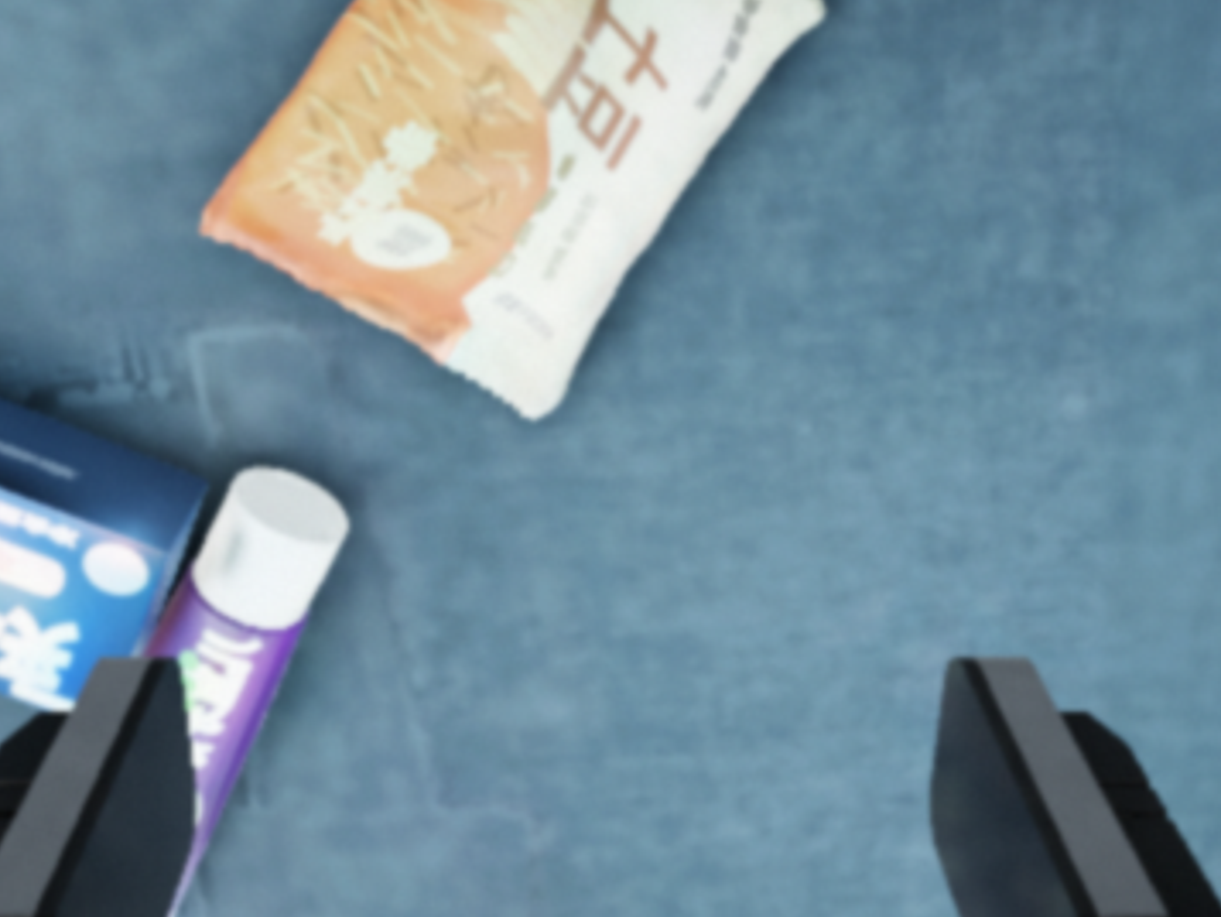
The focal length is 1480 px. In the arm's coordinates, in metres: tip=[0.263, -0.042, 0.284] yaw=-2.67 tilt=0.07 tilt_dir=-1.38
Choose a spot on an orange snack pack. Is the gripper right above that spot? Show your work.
Orange snack pack: pixel (429, 159)
Where the gripper would land: (541, 221)
Gap right in the image ≈ -0.027 m
Gap up in the image ≈ 0.016 m
Image right, in the arm's axes = (cos(yaw), sin(yaw)) = (cos(-2.67), sin(-2.67)) = (-0.891, -0.454)
Image up, in the arm's axes = (-sin(yaw), cos(yaw)) = (0.454, -0.891)
Move = gap right × image right + gap up × image up = -0.027 × (-0.891, -0.454) + 0.016 × (0.454, -0.891) = (0.031, -0.002) m
Goal = tip + move = (0.263, -0.042) + (0.031, -0.002) = (0.294, -0.044) m
Distance to move = √(0.031² + (-0.002)²) = 0.031 m
Lined up (within 0.02 m)? 0.031 ≥ 0.02, so no
